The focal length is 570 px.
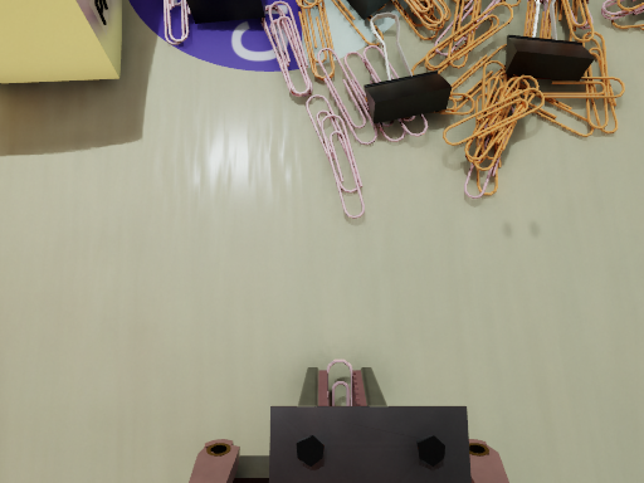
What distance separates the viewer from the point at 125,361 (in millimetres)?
220

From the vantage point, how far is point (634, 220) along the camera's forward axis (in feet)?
0.78

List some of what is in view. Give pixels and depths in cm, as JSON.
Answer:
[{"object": "black binder clip", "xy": [395, 98], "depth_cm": 22.7}]

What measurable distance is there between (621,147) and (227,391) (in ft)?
0.64

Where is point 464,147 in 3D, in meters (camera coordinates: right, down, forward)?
(0.061, -0.040, 0.244)

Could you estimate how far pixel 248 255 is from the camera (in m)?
0.23

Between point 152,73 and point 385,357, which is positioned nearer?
point 385,357

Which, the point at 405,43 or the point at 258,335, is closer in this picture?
the point at 258,335

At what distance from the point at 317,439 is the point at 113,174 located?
193 mm

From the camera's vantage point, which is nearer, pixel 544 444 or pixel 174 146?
pixel 544 444

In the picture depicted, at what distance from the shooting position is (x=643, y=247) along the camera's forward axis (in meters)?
0.23

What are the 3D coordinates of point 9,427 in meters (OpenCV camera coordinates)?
(-0.117, 0.070, 0.214)

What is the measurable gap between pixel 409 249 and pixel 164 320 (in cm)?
10.2

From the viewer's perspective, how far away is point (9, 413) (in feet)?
0.71

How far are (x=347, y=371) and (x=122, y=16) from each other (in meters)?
0.18

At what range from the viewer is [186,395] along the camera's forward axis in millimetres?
218

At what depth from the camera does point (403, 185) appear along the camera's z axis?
239mm

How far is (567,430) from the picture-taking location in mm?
216
